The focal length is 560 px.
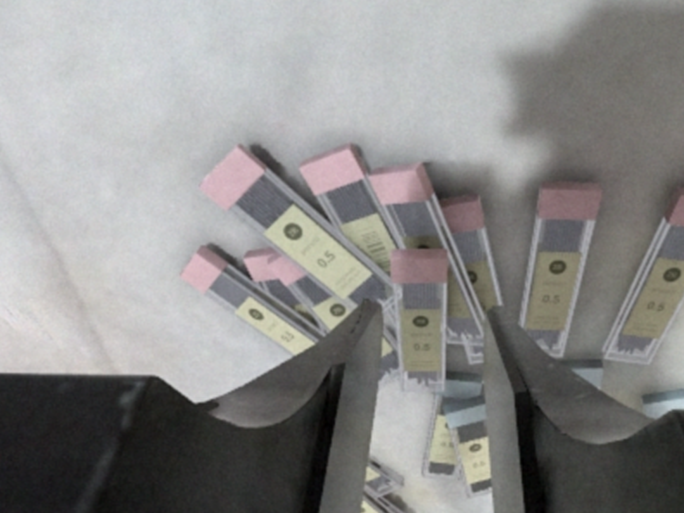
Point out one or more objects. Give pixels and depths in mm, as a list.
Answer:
- pink capped clear case (349, 182): 176 mm

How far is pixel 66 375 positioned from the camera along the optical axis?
0.04m

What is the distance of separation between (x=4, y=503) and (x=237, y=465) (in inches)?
0.95

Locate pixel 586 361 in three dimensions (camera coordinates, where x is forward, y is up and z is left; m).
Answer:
(0.209, -0.042, -0.097)

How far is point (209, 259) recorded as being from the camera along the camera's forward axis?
7.94 inches

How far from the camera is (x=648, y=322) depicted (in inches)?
7.39

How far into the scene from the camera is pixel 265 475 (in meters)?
0.07

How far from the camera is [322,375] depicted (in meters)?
0.10

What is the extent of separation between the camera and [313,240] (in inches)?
7.25

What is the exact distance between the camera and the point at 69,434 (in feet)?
0.12

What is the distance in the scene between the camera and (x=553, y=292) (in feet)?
0.61

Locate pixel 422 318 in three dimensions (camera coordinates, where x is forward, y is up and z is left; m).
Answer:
(0.192, -0.022, -0.029)
